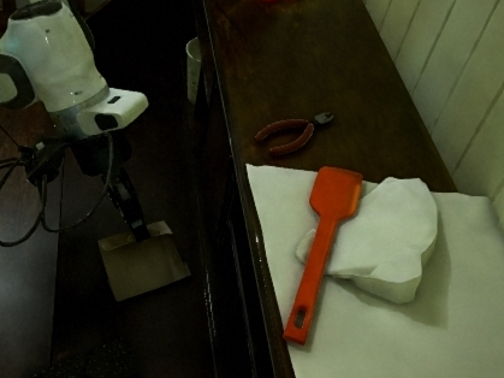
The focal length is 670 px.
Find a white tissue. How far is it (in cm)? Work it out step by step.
Location: (387, 255)
Opposite edges: (347, 217), (432, 250)
Size in pixels = sqrt((432 - 347)^2 + (250 - 217)^2) = 91 px
Real size ≈ 9.8 cm
Distance = focal length * real size / size in pixels = 670 * 9.8 / 91 = 72.2 cm
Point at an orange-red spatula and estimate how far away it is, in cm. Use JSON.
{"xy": [338, 196], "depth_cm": 79.4}
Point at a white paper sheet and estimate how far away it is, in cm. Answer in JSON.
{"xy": [499, 355], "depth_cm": 66.9}
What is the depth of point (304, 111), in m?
0.922
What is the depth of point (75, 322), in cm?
95.5
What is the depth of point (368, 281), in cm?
70.5
